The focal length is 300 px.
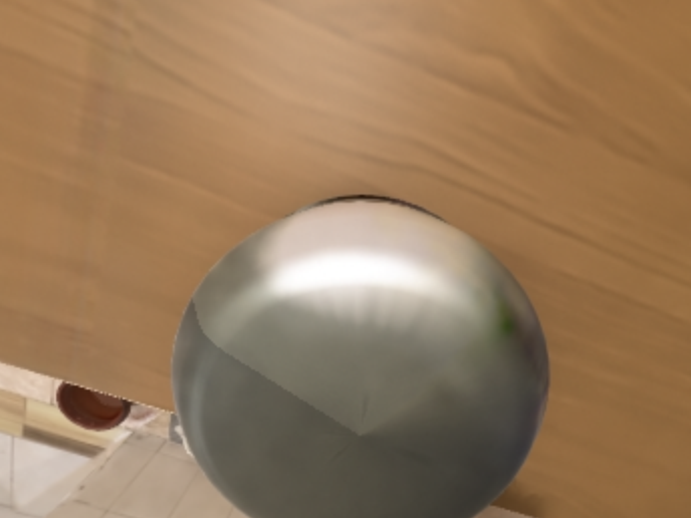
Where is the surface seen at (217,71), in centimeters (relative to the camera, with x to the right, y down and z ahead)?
(-4.3, -6.3, 12.2)

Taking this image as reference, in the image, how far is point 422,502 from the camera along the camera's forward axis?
0.07 meters

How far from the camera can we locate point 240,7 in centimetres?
11.8

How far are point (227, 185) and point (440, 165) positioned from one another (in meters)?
0.08

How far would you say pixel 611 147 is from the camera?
0.368ft

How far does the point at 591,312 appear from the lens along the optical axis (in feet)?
0.40

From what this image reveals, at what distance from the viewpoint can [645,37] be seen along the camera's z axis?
107 mm

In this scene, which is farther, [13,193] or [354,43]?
[13,193]

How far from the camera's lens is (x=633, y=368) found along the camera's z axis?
124 millimetres

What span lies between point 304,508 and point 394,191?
0.11 meters

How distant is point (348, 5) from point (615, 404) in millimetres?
204

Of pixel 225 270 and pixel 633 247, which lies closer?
pixel 225 270

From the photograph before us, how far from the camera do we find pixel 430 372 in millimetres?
68

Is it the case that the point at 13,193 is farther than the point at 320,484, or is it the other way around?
the point at 13,193

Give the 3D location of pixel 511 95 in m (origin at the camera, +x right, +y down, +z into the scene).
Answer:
(0.062, -0.057, 0.113)

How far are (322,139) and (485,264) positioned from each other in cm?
7.9

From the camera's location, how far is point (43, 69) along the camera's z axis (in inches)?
5.01
